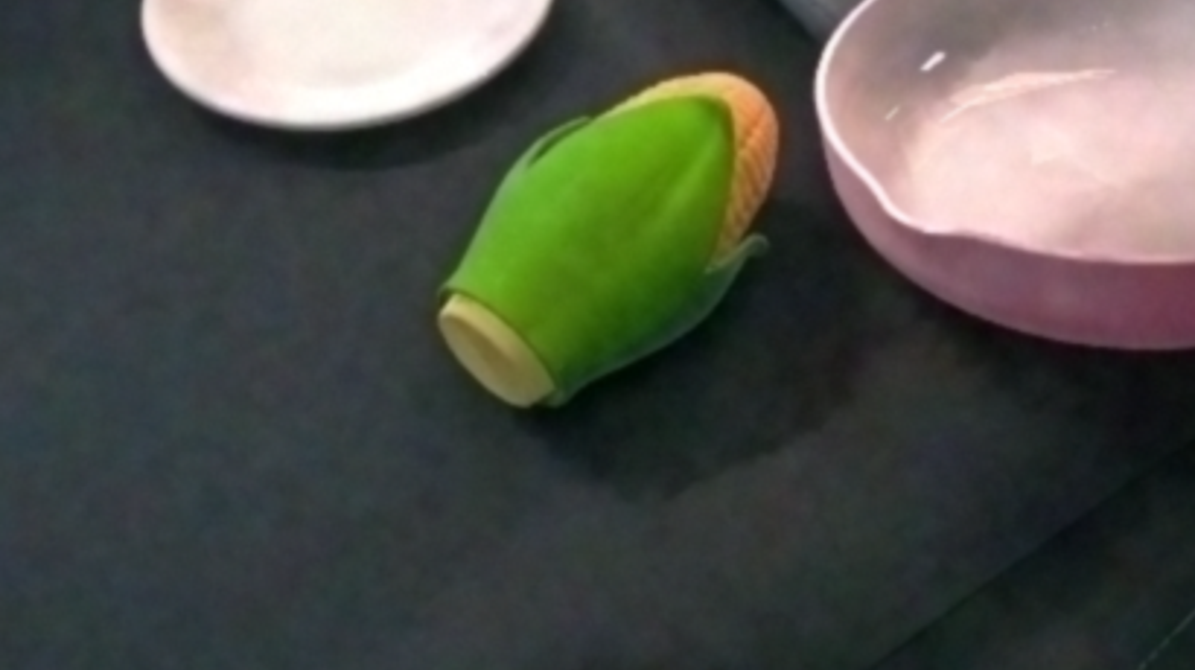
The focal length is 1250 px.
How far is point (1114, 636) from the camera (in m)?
0.203
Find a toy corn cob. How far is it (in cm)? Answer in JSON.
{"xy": [636, 272], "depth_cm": 20.9}
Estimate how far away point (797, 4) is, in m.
0.285
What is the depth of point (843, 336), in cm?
24.2
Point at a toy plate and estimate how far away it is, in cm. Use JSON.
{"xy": [327, 1], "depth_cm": 30.7}
